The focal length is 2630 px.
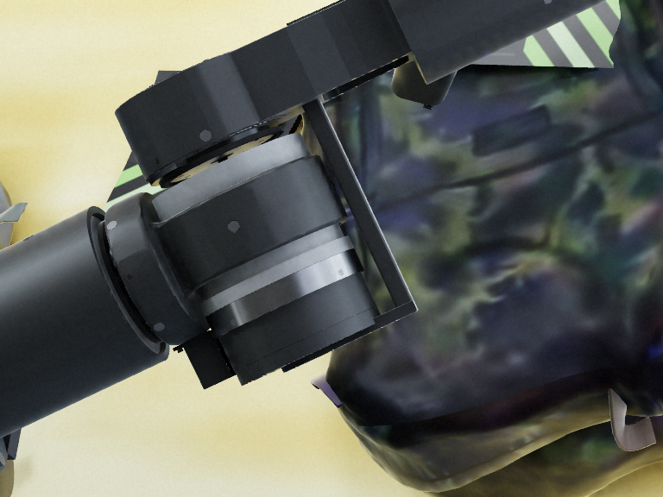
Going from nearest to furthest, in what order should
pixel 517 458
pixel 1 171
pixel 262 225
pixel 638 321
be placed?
1. pixel 262 225
2. pixel 638 321
3. pixel 517 458
4. pixel 1 171

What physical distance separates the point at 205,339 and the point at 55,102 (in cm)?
107.6

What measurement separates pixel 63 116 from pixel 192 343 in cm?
105.9

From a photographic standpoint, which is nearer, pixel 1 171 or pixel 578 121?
pixel 578 121

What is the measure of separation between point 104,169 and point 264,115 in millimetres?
1030

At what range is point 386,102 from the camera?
7.229ft

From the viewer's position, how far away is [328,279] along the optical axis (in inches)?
59.83

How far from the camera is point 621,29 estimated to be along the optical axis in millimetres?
2127

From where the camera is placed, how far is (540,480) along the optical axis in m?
2.15

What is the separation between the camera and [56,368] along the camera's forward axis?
1542 millimetres

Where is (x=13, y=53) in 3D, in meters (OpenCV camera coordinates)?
(-0.320, -0.197, 2.650)

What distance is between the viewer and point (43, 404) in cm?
156.2

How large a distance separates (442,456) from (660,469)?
8.72 inches

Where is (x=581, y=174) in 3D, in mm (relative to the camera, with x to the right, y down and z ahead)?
(198, -59, 2089)

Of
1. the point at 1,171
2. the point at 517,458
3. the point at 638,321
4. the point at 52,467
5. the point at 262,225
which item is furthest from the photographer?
the point at 1,171

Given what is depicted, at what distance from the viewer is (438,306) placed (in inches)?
81.29

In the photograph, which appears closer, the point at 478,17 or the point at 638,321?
the point at 478,17

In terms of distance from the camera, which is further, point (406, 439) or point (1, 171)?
point (1, 171)

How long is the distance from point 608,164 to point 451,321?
178 mm

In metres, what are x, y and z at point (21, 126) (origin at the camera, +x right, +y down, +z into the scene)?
(-0.307, -0.121, 2.604)

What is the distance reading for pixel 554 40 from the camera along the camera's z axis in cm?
214.8

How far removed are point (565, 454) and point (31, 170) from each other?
2.331 ft

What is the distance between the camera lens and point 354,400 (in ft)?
6.73
